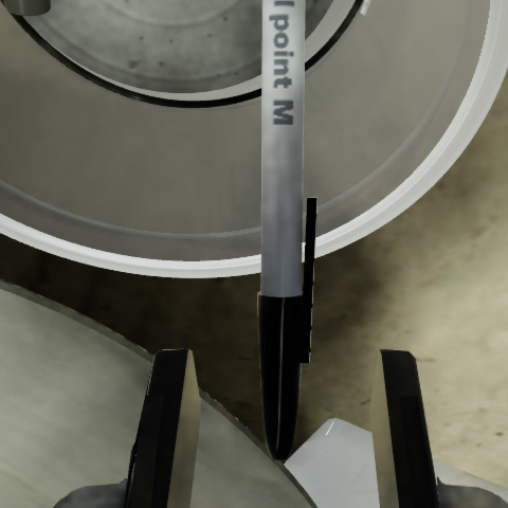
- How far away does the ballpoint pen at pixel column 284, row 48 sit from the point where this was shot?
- around 12.9 cm
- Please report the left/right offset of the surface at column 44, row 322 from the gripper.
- left by 4.9 cm
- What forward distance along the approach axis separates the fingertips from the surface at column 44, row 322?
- around 1.0 cm
